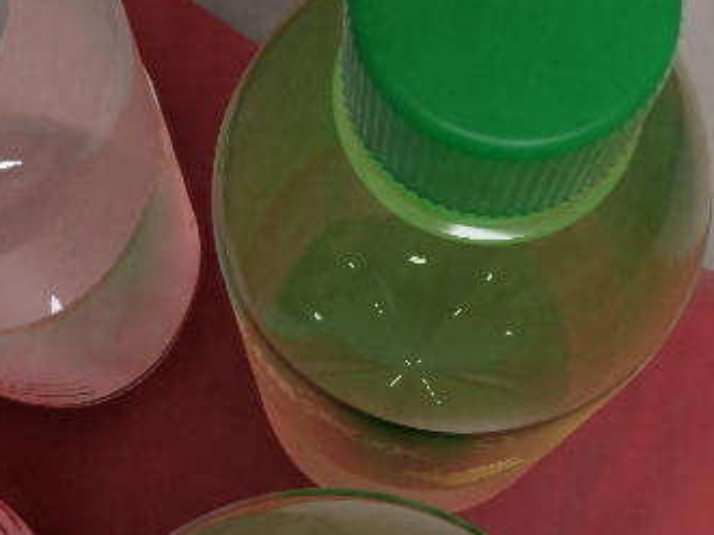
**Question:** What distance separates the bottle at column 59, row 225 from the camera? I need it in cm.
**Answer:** 22.7 centimeters.

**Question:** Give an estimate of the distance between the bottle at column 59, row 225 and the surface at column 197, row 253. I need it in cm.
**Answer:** 10.9 centimeters.

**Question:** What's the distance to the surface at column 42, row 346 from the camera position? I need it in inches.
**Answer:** 10.8 inches.

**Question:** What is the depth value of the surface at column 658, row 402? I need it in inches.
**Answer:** 13.9 inches.

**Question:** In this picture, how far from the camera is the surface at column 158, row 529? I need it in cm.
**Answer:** 34.6 centimeters.

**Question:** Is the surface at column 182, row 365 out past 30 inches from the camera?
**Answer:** Nope.

